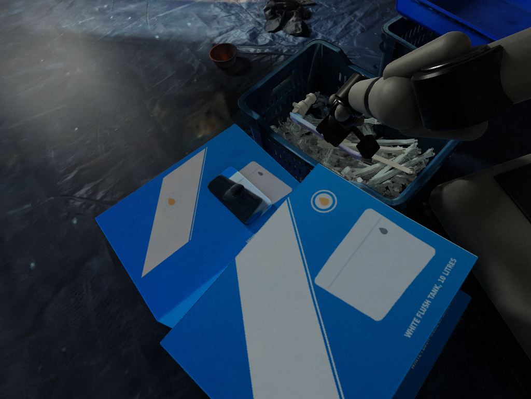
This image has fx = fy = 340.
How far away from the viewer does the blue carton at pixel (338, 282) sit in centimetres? Its depth is about 62.4 cm.
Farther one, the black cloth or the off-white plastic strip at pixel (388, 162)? the black cloth
